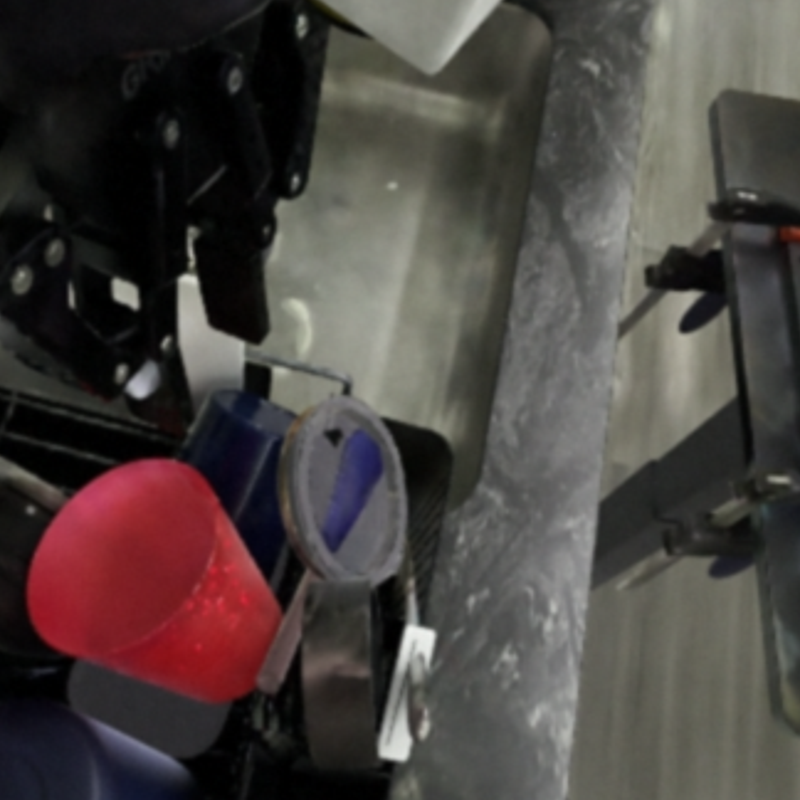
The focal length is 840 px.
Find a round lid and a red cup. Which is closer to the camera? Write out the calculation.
Round lid: pixel (359, 514), depth: about 38.9 cm
Red cup: pixel (127, 566), depth: about 34.6 cm
Comparison: 34.6 < 38.9
Answer: red cup
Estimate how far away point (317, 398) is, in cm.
75.9
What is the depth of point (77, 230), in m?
0.211
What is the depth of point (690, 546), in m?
0.689
